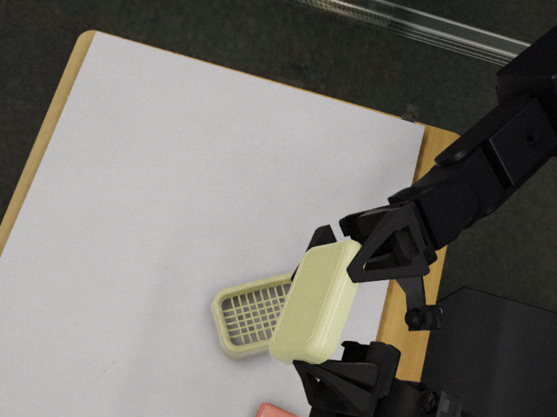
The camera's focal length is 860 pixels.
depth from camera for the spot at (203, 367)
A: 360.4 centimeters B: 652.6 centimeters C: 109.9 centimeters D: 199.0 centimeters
C: 109.9 centimeters

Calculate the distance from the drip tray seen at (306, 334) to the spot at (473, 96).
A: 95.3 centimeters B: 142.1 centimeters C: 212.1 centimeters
B: 142.1 centimeters

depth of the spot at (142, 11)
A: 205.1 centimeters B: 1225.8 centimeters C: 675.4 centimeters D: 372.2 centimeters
A: 205.1 centimeters

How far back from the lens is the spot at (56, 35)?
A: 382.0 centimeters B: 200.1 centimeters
B: 200.1 centimeters

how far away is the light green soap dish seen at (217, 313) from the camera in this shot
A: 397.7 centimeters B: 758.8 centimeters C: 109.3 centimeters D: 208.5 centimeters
C: 109.3 centimeters

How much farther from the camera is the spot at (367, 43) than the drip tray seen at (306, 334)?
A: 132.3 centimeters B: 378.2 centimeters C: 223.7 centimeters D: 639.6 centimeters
A: 132.3 centimeters

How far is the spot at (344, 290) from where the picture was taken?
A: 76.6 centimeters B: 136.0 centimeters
A: 76.6 centimeters

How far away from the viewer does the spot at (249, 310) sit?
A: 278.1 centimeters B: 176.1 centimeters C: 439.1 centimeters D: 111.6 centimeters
D: 111.6 centimeters

